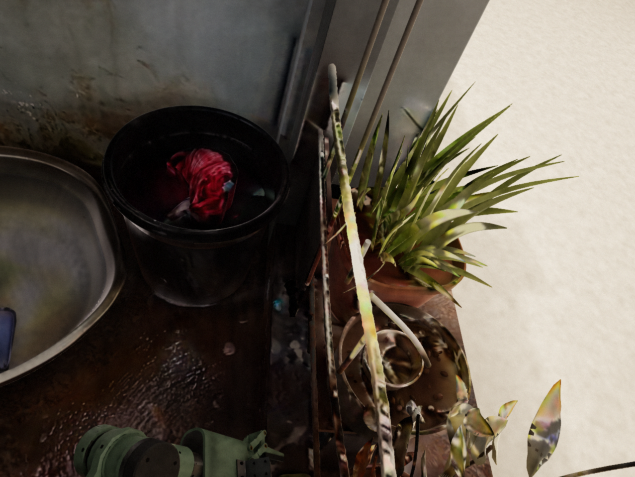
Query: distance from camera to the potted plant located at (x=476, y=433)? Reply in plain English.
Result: Maybe 45.4 centimetres.
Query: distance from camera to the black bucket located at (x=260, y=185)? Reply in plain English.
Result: Maybe 109.0 centimetres.
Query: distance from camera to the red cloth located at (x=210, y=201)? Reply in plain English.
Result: Maybe 94.6 centimetres.
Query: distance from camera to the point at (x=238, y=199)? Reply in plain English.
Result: Maybe 104.9 centimetres.
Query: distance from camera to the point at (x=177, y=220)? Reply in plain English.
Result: Maybe 97.6 centimetres.
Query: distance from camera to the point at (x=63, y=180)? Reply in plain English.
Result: Maybe 106.9 centimetres.
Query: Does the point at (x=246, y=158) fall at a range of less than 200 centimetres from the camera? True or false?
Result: true
